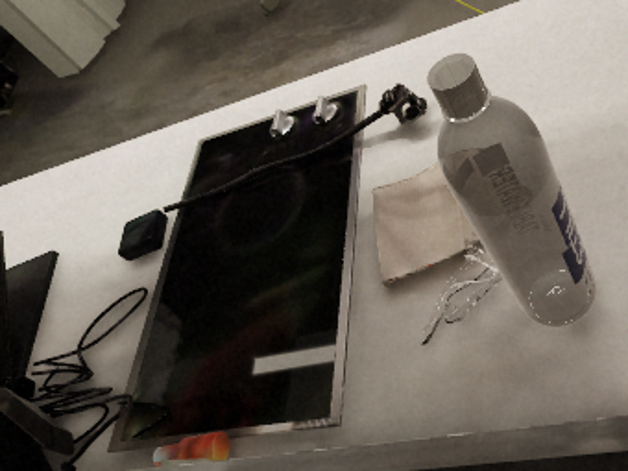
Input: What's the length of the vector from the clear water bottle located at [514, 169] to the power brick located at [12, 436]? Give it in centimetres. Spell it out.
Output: Seventy-two centimetres.
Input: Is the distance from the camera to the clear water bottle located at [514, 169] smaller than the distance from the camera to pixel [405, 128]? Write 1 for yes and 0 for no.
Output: 1
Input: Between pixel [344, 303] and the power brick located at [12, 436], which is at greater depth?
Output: The power brick located at [12, 436].
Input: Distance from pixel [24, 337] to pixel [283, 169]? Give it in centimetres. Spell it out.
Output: Forty-four centimetres.
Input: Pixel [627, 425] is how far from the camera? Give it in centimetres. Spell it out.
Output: Thirty-seven centimetres.
